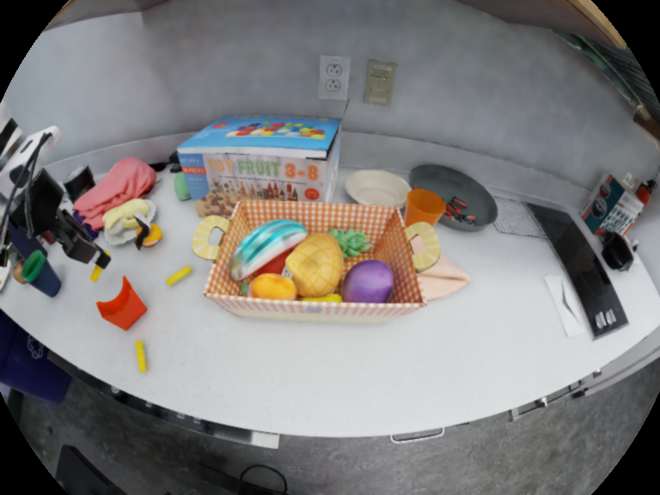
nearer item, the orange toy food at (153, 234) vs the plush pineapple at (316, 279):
the plush pineapple
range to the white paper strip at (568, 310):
37.3 cm
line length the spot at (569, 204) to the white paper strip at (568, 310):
63.9 cm
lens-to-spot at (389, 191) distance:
58.4 cm
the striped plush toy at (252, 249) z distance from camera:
31.7 cm
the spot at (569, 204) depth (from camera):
68.6 cm
